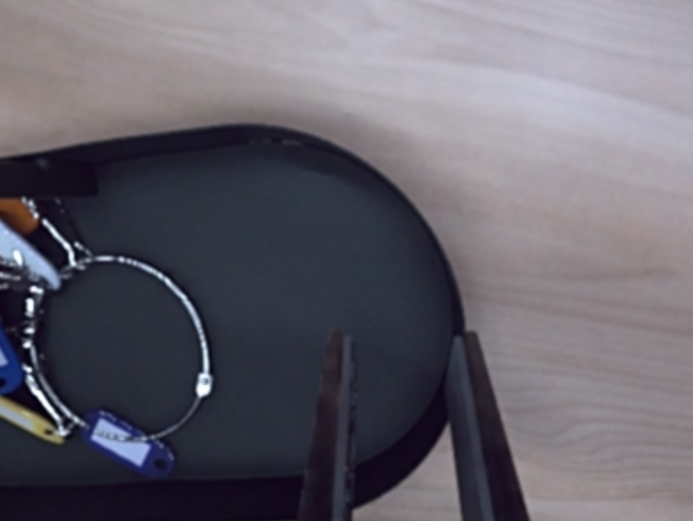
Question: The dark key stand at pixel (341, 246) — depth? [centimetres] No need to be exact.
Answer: Roughly 18 centimetres

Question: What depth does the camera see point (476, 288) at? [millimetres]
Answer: Roughly 180 millimetres

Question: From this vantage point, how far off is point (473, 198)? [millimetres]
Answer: Roughly 176 millimetres

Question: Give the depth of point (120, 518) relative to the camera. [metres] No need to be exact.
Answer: Roughly 0.19 metres

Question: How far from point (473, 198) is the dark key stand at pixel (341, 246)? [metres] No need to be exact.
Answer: Roughly 0.06 metres

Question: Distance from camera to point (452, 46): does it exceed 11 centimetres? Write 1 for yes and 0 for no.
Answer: 1

